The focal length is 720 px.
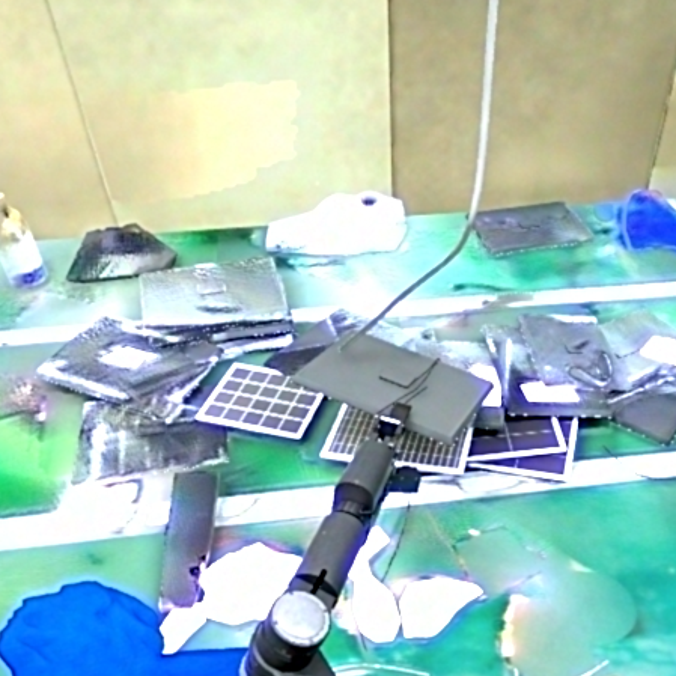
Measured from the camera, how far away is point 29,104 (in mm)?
2184

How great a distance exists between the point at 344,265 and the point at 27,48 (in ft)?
3.97

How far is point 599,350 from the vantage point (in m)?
1.15

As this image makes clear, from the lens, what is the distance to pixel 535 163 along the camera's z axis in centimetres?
234.7

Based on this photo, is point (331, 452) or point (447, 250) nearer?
point (331, 452)

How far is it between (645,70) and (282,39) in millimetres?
1089

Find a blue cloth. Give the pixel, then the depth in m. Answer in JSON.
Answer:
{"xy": [651, 211], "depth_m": 1.495}

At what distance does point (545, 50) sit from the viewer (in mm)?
2134

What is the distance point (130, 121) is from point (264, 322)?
48.52 inches

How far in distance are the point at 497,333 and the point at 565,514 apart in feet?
1.18

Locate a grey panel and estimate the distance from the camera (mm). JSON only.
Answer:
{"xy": [362, 386], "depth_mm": 943}

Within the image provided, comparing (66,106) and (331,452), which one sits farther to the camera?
(66,106)

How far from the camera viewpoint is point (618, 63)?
85.18 inches

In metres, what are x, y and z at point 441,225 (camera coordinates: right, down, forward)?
(0.229, -0.244, 1.575)

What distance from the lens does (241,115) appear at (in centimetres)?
220.9

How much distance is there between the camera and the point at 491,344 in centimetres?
116.4

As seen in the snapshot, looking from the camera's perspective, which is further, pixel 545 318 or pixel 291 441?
pixel 545 318

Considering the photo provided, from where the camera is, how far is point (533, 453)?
0.99 meters

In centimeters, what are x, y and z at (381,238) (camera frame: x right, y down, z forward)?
(9.4, -20.4, 151.4)
